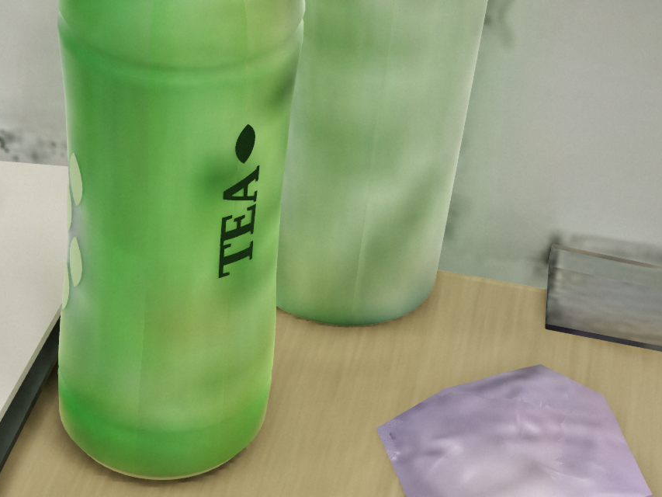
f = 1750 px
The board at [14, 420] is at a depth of 54.0 cm.
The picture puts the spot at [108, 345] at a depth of 50.0 cm.
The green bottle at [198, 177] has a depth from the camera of 46.3 cm.
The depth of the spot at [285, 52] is 45.9 cm.
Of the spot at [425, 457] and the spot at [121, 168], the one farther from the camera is the spot at [425, 457].
